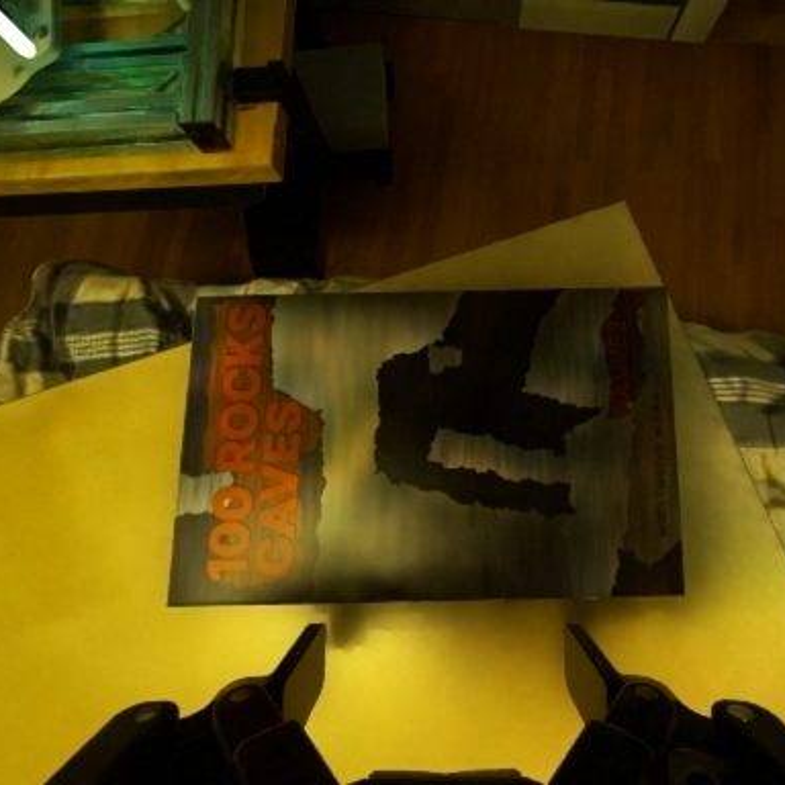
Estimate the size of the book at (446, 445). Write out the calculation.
Real span ≈ 16.9 cm
Edge pixels: (182, 451), (676, 441)
Span in pixels = √((676 − 182)² + (451 − 441)²) = 494 px
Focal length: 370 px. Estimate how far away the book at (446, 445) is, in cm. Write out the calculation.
Distance = focal length × real span ÷ span in pixels = 370 × 16.9 ÷ 494 = 12.7 cm
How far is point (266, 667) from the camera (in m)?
0.145
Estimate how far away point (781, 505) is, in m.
0.516
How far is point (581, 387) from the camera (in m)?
0.130
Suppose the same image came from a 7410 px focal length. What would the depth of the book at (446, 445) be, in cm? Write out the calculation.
Distance = focal length × real span ÷ span in pixels = 7410 × 16.9 ÷ 494 = 253.5 cm
